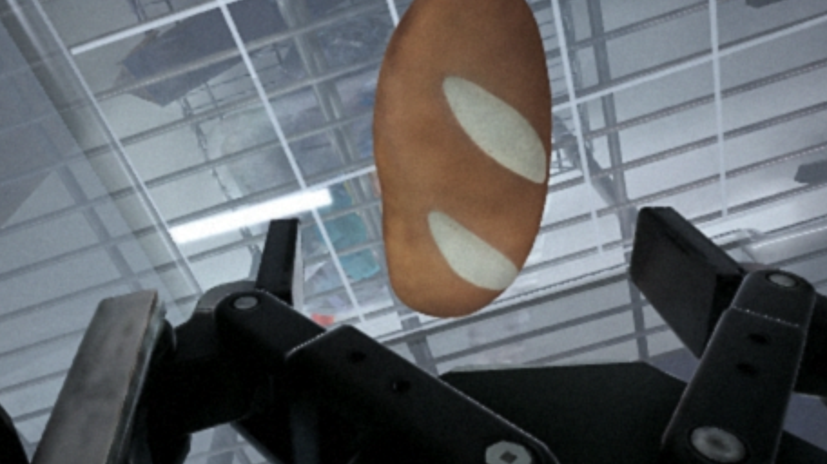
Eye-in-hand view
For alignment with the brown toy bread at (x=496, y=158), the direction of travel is right.
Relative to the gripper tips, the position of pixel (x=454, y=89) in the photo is higher.
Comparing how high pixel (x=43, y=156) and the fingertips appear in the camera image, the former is higher.
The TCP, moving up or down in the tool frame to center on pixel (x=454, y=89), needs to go 1 inch up.
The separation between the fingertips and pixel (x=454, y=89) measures 2 inches.
